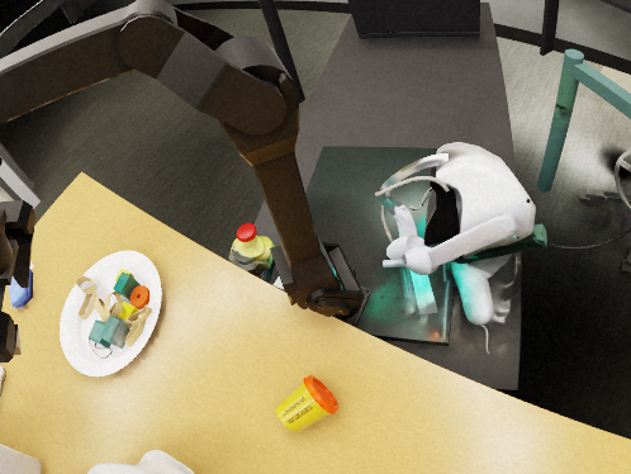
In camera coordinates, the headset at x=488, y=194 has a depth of 0.413m.
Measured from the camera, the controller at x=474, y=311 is 0.494m away.
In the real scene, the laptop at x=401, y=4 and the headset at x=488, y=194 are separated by 0.757m, point to point.
